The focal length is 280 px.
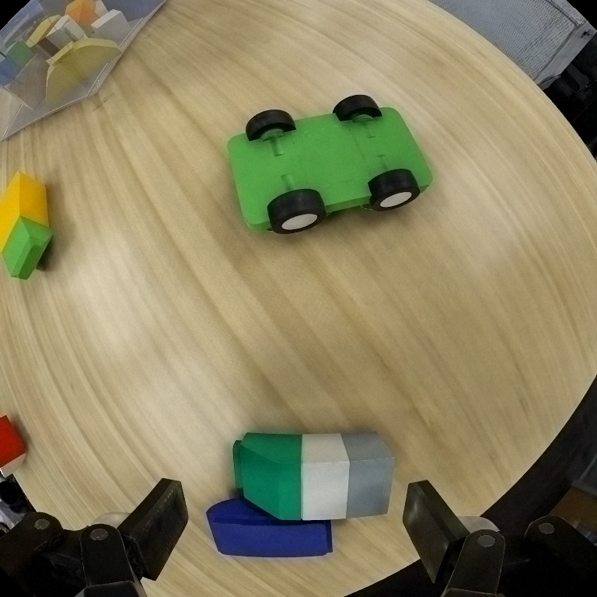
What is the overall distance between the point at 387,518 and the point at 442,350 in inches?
4.25

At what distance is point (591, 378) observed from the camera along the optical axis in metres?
0.12

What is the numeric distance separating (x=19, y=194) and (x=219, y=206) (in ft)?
0.53

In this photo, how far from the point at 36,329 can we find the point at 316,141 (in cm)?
22.6

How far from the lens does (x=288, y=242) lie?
0.14 meters

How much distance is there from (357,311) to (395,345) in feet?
0.09

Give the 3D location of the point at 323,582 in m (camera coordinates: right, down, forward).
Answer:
(0.018, 0.197, 0.118)

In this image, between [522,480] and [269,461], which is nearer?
[269,461]

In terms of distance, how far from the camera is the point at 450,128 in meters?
0.14

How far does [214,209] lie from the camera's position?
14.1 cm

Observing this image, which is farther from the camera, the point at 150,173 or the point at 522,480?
the point at 522,480

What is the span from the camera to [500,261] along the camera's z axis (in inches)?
5.32

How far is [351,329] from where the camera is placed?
0.440 feet

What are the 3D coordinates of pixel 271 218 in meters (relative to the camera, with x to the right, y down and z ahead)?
(-0.011, -0.034, 0.114)

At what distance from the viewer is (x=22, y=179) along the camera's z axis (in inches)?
4.71

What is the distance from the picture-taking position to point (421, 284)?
135 mm

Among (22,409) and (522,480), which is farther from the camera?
(522,480)
